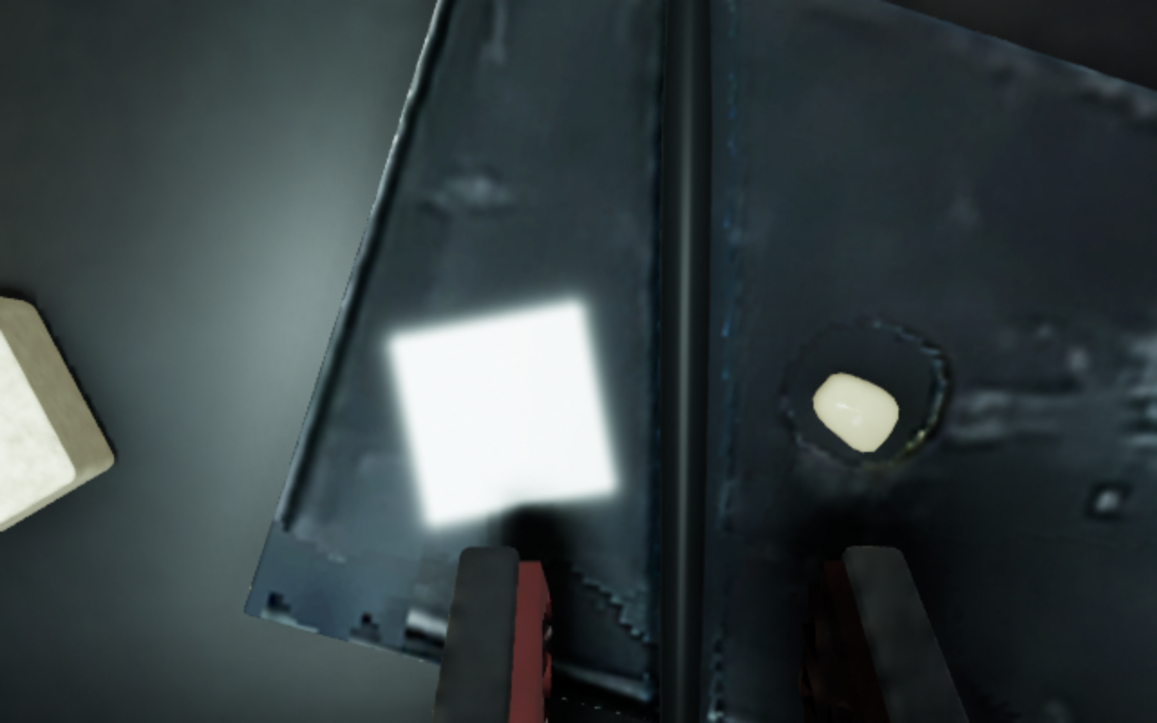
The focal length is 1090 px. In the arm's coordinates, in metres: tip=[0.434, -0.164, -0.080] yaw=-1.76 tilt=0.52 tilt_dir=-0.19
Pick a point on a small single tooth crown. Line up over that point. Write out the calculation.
Small single tooth crown: pixel (861, 402)
Where the gripper would land: (665, 582)
Error right in the image ≈ 0.020 m
Error up in the image ≈ 0.020 m
Image right, in the arm's axes = (cos(yaw), sin(yaw)) = (cos(-1.76), sin(-1.76)) = (-0.188, -0.982)
Image up, in the arm's axes = (-sin(yaw), cos(yaw)) = (0.982, -0.188)
Move = error right * image right + error up * image up = 0.020 * (-0.188, -0.982) + 0.020 * (0.982, -0.188) = (0.016, -0.023) m
Target = tip + move = (0.434, -0.164) + (0.016, -0.023) = (0.450, -0.187) m
Length of the move = sqrt(0.016^2 + (-0.023)^2) = 0.028 m
Lined up already (within 0.02 m)? 0.028 >= 0.02, so no
